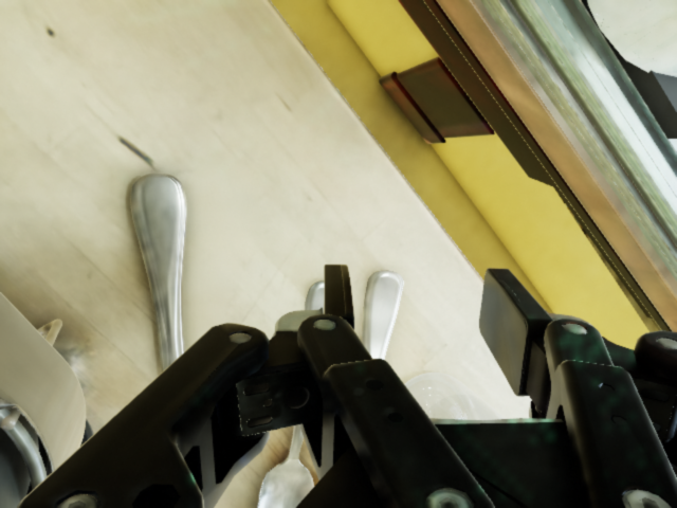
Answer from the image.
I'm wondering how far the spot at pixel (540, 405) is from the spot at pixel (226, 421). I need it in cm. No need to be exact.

7

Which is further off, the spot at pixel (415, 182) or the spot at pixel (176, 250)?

spot at pixel (415, 182)

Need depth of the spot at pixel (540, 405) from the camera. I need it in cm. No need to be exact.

13

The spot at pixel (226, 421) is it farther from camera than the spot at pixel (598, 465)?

yes

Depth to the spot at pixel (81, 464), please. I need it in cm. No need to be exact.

8

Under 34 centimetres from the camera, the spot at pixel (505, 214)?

no

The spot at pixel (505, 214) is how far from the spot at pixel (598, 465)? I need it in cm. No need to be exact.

49

